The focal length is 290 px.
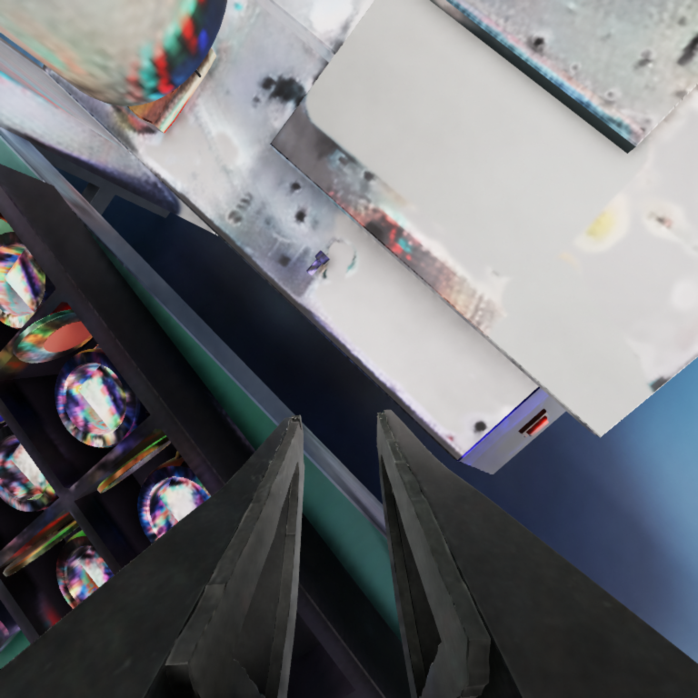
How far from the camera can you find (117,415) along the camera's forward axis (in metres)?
0.145

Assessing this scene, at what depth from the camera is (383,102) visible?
0.150 m

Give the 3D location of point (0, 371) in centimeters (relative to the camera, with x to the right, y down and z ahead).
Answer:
(-16.1, 1.0, 13.5)

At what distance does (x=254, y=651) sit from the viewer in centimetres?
6.3

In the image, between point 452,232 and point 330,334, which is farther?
point 330,334

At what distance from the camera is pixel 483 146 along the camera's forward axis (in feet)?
0.470

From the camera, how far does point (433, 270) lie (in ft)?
0.497

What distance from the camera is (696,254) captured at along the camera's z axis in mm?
131

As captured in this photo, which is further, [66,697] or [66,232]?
[66,232]

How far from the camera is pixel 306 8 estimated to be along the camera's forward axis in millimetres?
182

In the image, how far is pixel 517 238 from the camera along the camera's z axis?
143 mm

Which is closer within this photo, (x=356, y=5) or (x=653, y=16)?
(x=653, y=16)

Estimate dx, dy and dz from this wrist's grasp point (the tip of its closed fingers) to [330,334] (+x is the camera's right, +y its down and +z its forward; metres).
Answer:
(-0.010, -0.036, 0.109)

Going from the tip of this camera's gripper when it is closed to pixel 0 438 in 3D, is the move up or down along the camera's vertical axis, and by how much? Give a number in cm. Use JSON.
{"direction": "down", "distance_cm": 2.0}

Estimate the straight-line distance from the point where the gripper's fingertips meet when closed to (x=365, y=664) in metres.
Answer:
0.101

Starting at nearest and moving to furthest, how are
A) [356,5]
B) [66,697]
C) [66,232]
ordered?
1. [66,697]
2. [66,232]
3. [356,5]

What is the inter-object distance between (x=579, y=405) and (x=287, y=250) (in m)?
0.195

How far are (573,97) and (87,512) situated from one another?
288mm

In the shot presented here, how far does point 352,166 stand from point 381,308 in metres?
0.084

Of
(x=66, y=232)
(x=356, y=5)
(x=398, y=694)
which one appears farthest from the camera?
(x=356, y=5)

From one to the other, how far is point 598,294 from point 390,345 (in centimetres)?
11.1

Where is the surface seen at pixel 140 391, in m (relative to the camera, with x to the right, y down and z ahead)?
(-0.087, 0.018, 0.122)

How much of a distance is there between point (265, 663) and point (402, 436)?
2.19 inches

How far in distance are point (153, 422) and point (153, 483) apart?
37 mm

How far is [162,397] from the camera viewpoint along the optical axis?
122mm

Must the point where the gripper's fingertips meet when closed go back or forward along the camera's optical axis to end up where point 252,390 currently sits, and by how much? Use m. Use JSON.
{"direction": "forward", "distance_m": 0.052}

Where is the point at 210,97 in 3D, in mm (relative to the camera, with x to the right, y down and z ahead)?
(-99, -180, 210)
